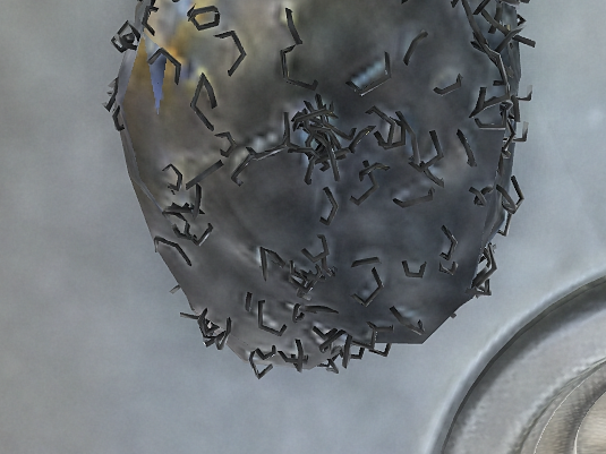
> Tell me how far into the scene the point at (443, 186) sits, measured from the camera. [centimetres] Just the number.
12
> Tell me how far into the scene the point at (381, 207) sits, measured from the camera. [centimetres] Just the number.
12
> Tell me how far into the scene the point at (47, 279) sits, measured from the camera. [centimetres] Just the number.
17
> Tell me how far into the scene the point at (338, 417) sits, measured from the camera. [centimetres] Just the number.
18
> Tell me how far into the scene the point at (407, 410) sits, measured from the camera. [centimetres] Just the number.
17
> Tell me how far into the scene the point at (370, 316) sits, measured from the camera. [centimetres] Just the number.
13
